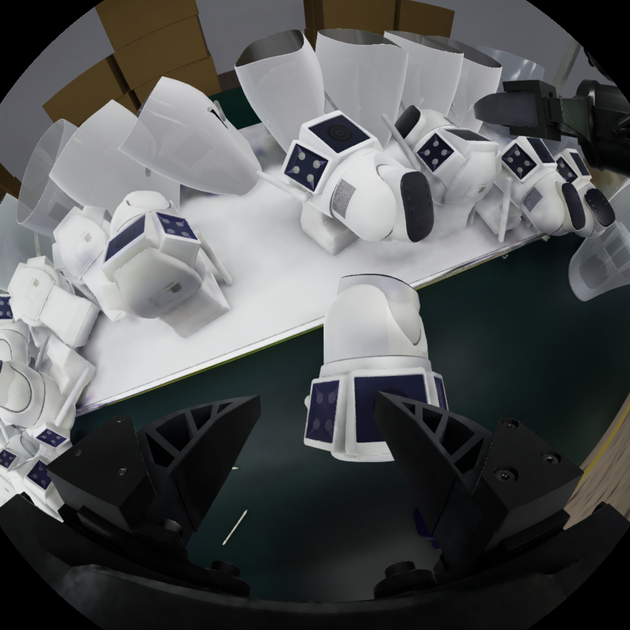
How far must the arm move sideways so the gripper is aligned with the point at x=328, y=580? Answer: Right 1.7 cm
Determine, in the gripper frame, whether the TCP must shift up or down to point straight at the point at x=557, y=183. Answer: Up
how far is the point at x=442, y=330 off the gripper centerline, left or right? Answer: Right 17.4 cm
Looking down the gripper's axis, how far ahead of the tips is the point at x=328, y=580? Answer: ~6.2 cm
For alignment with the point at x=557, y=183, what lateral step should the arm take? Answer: Right 32.3 cm
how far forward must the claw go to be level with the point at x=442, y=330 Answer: ~21.5 cm
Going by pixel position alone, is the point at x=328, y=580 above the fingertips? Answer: No
